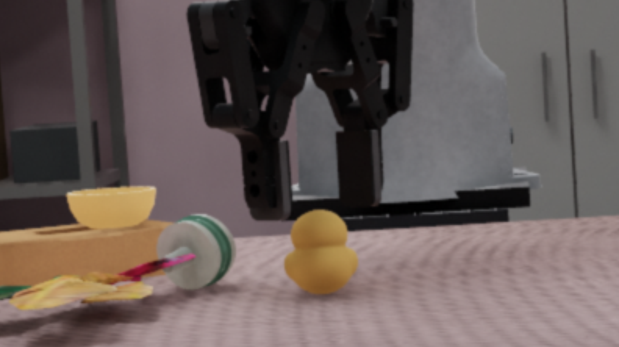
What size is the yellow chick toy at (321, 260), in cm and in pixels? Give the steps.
Real span ~ 4.1 cm
Edge pixels: (321, 209), (321, 293)
Span in pixels = 293 - 209 = 84 px
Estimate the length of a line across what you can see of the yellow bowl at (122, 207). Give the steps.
Real span ~ 4.5 cm
Edge pixels: (70, 209), (153, 205)
Span in pixels = sqrt((153 - 70)**2 + (209 - 205)**2) = 83 px
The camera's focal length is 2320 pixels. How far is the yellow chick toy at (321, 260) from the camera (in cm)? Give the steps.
Distance from the camera = focal length * real span / span in pixels = 2320 * 4.1 / 84 = 113.2 cm
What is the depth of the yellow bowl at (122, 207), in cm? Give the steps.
Distance from the camera = focal length * real span / span in pixels = 2320 * 4.5 / 83 = 125.8 cm
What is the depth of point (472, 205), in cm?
157.4
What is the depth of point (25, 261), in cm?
121.9
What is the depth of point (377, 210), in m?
1.576
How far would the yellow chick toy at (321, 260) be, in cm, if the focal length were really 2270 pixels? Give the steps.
Distance from the camera = focal length * real span / span in pixels = 2270 * 4.1 / 84 = 110.8 cm
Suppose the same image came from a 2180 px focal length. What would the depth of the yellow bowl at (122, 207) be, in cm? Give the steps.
Distance from the camera = focal length * real span / span in pixels = 2180 * 4.5 / 83 = 118.2 cm
